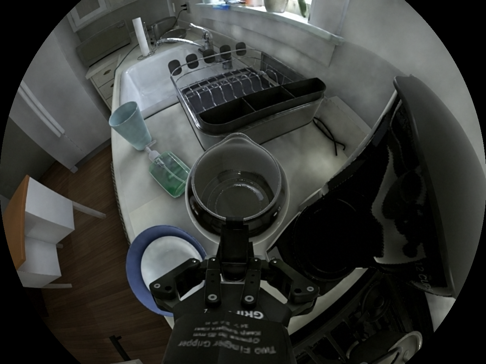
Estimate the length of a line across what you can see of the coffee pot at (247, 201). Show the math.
Physical size ≈ 12.3 cm
Edge pixels: (187, 178), (273, 232)
Size in the image = √((273 − 187)² + (232 − 178)²) = 102 px
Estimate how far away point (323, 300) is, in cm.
26.7
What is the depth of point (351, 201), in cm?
29.8
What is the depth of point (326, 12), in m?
0.212
